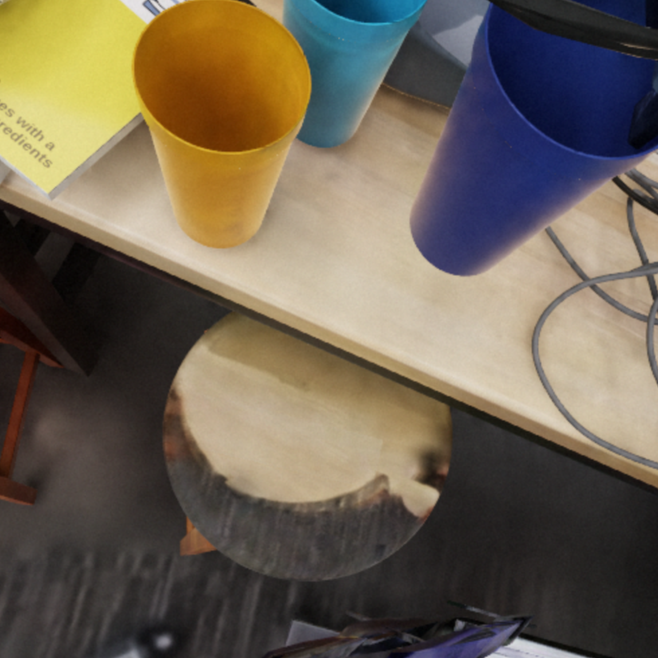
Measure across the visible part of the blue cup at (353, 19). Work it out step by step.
Actual size ≈ 8.3 cm
Endpoints: (282, 19), (417, 19)
Size in the image = 417 − 282 = 135 px
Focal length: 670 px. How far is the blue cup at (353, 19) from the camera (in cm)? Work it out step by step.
Distance from the camera = focal length × actual size ÷ size in the image = 670 × 8.3 ÷ 135 = 41.2 cm
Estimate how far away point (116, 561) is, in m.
1.27
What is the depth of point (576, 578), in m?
1.53
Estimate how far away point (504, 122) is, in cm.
24.5
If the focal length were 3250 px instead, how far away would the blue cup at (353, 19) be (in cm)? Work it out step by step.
Distance from the camera = focal length × actual size ÷ size in the image = 3250 × 8.3 ÷ 135 = 199.8 cm
